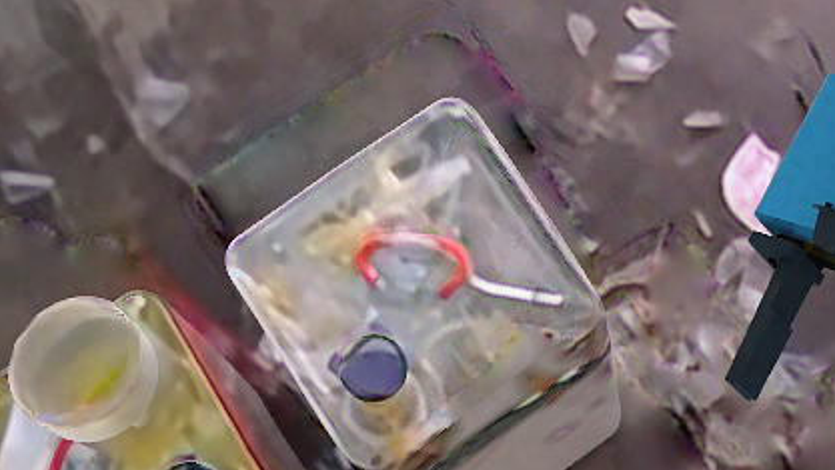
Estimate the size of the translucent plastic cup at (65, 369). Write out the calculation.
Physical size ≈ 11.2 cm
Opposite edges: (8, 369), (157, 369)
Size in the image = 157 - 8 = 149 px
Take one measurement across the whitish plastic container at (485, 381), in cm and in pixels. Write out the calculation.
Physical size ≈ 24.3 cm
Opposite edges: (316, 412), (566, 245)
Size in the image = sqrt((566 - 316)^2 + (412 - 245)^2) = 301 px
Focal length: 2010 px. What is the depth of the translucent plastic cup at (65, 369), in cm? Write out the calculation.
Depth = focal length * physical size / size in the image = 2010 * 11.2 / 149 = 151.1 cm
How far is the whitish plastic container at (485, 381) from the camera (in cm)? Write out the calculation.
Depth = focal length * physical size / size in the image = 2010 * 24.3 / 301 = 162.3 cm
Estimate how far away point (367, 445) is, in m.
1.585
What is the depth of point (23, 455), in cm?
164.5
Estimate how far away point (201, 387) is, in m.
1.630
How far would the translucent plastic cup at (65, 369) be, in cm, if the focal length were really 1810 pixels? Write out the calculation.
Depth = focal length * physical size / size in the image = 1810 * 11.2 / 149 = 136.1 cm
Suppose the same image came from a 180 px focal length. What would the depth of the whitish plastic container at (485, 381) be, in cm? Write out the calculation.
Depth = focal length * physical size / size in the image = 180 * 24.3 / 301 = 14.5 cm
